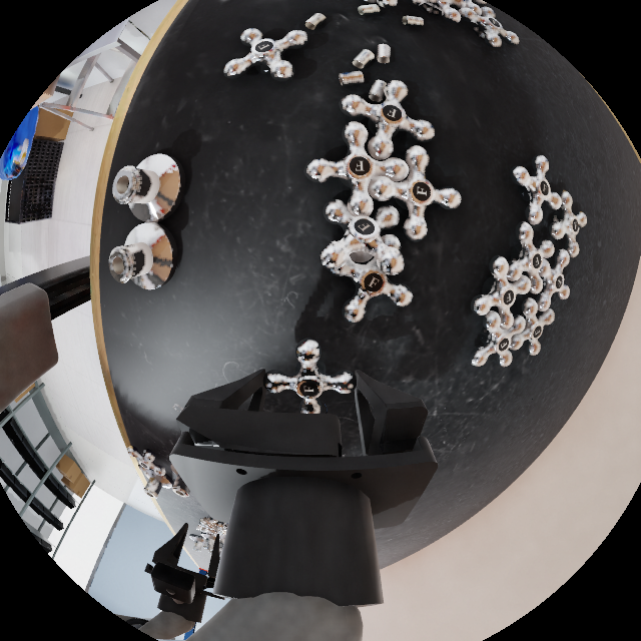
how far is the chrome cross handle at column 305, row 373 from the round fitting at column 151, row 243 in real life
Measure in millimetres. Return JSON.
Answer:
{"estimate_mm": 153}
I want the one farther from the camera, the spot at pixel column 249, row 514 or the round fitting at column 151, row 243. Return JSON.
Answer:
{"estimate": "round fitting at column 151, row 243"}
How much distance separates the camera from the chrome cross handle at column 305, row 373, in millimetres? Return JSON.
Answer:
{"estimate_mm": 161}
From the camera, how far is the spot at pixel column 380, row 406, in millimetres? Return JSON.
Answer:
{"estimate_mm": 108}
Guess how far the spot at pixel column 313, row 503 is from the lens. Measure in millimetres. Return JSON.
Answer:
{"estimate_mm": 63}
